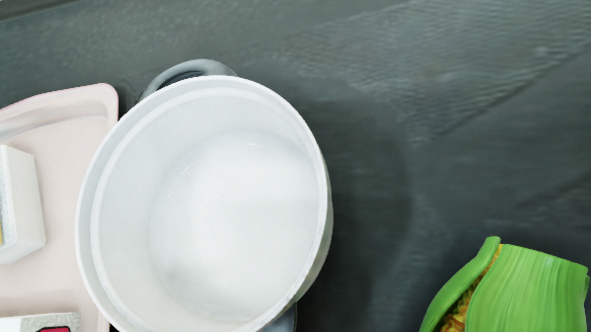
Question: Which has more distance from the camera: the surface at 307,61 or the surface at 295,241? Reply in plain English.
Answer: The surface at 307,61, I'd say.

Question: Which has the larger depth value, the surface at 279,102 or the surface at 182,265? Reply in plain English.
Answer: The surface at 182,265 is more distant.

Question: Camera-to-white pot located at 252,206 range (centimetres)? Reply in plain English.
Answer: I'd say 18.7 cm.

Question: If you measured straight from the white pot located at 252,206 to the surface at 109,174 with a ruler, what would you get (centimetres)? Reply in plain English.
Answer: ~7.3 cm

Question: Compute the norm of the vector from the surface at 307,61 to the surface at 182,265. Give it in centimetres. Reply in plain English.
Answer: Somewhere around 13.8 cm.

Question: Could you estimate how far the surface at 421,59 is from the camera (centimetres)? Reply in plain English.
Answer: It's about 19.4 cm away.

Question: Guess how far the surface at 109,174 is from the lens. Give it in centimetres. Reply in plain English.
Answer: 16.5 cm from the camera.

